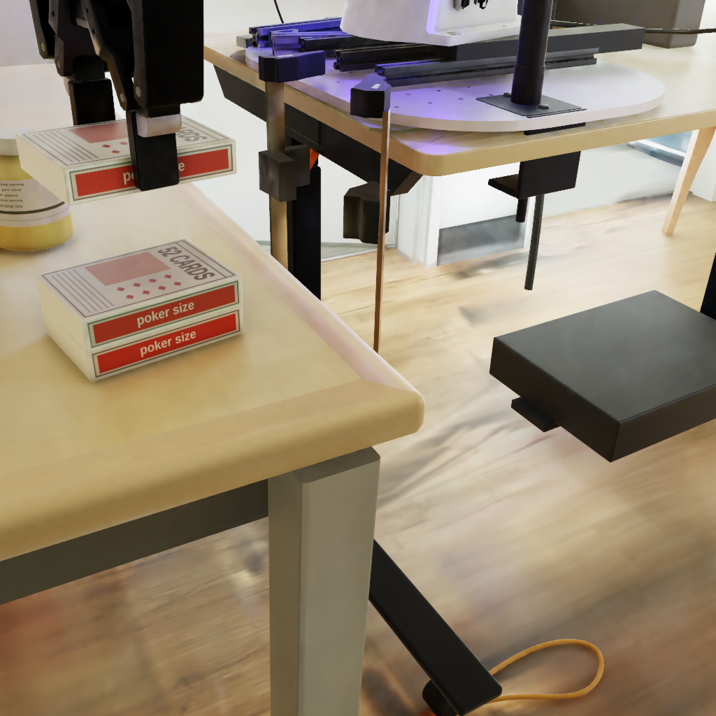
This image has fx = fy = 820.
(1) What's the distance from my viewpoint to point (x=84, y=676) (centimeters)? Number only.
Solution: 117.4
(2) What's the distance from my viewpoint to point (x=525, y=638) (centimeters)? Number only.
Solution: 125.0
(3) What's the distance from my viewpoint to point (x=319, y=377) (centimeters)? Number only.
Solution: 42.7
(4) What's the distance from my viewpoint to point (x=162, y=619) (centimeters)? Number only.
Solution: 126.6
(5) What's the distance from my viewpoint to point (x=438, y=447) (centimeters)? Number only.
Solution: 165.8
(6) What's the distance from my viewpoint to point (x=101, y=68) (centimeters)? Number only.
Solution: 42.6
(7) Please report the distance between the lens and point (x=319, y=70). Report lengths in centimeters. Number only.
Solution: 85.0
